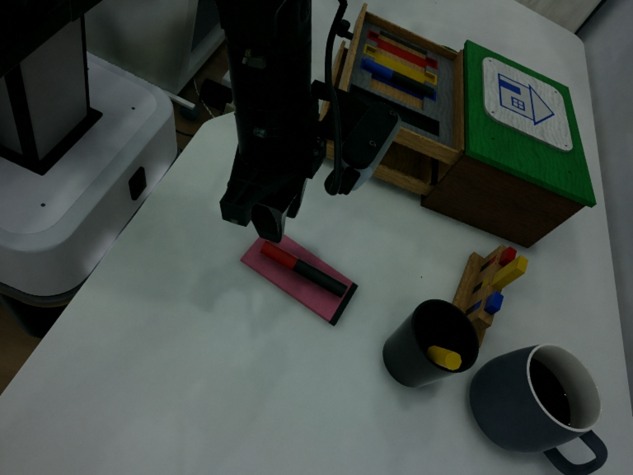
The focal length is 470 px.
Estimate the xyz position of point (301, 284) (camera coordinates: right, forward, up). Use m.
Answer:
(-0.016, 0.477, -0.048)

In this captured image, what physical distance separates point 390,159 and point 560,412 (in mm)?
344

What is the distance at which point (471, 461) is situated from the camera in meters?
0.443

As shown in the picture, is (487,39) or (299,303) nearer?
(299,303)

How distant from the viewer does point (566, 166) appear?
0.566 m

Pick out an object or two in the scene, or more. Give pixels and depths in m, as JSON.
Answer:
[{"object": "yellow cylinder", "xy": [442, 355], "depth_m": 0.390}, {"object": "wooden block holder", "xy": [475, 276], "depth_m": 0.560}, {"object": "chest", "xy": [504, 182], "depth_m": 0.549}, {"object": "dark container", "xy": [438, 324], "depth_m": 0.466}, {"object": "grey cup", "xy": [555, 401], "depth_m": 0.456}, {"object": "drawing", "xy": [540, 115], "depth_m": 0.604}]

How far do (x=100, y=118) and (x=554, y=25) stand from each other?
3.376ft

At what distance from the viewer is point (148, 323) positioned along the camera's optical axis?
410mm

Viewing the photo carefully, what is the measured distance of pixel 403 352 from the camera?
430mm

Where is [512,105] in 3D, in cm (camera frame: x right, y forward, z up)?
(24.8, 59.3, 16.8)

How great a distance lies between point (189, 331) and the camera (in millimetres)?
419

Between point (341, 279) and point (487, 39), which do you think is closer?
point (341, 279)

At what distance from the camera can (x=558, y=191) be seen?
54.0cm

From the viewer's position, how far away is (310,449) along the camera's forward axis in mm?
400

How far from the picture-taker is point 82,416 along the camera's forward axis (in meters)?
0.356

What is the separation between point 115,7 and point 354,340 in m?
1.296

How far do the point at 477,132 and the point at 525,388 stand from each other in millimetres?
286

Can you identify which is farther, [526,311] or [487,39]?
[487,39]
